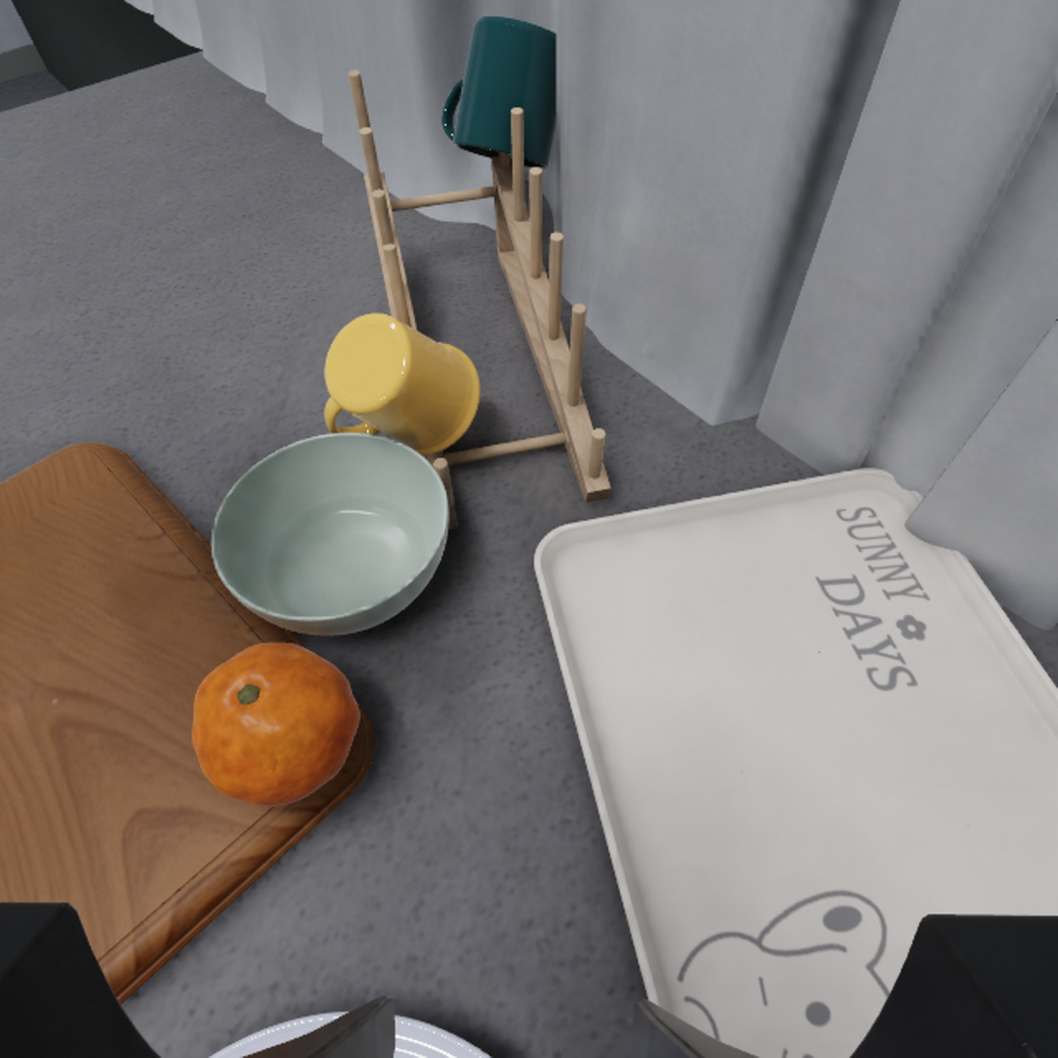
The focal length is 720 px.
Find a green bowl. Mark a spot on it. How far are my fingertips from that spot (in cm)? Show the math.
Where the fingertips would meet: at (514, 1019), depth ~ 13.8 cm
Green bowl: at (326, 566), depth ~ 46.6 cm
Forward = object depth - fingertip depth = 46.6 - 13.8 = 32.8 cm
Right of the fingertips ~ -12.8 cm
Down from the fingertips ~ -7.0 cm
Straight-line distance = sqrt(forward**2 + right**2 + down**2) = sqrt(32.8**2 + (-12.8)**2 + (-7.0)**2) = 35.9 cm
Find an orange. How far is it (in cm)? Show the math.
Position in the image: (275, 726)
Opposite edges: (231, 659), (317, 788)
Apparent size = sqrt((317 - 231)**2 + (788 - 659)**2) = 155 px
Real size ~ 7.1 cm
Distance from the camera = focal length * real size / apparent size = 720 * 7.1 / 155 = 33.0 cm
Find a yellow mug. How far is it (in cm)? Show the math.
Position in the image: (412, 404)
Opposite edges: (325, 365), (479, 402)
Apparent size = sqrt((479 - 325)**2 + (402 - 365)**2) = 158 px
Real size ~ 9.9 cm
Distance from the camera = focal length * real size / apparent size = 720 * 9.9 / 158 = 45.1 cm
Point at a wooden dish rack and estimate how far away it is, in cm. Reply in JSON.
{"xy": [584, 453], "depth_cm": 49.4}
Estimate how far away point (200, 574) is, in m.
0.447
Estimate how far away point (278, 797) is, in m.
0.324
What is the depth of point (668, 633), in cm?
42.9
